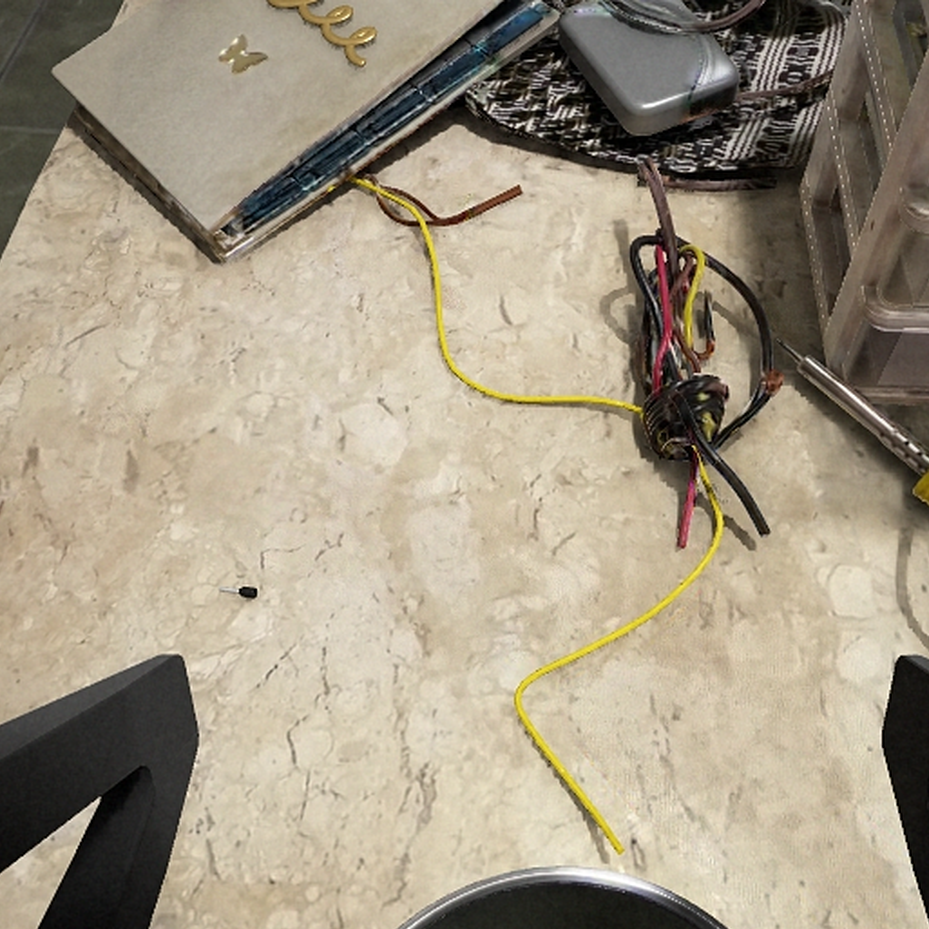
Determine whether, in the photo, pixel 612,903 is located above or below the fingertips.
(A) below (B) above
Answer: A
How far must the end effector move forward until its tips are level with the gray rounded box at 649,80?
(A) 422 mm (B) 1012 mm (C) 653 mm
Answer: A
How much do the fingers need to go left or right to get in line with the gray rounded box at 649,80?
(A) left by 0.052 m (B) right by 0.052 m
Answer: B
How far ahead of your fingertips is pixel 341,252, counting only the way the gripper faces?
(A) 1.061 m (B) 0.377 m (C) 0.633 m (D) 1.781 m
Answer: B
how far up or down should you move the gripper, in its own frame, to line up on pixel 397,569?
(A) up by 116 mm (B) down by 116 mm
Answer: B
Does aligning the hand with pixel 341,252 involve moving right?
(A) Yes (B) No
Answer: B
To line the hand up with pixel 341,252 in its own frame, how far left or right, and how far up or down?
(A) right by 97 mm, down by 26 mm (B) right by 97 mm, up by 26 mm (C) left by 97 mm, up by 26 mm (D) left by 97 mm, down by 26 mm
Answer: D
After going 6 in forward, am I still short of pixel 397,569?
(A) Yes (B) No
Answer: A
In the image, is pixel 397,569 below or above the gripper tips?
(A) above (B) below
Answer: A
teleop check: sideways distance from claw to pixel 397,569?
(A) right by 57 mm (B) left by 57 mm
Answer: B
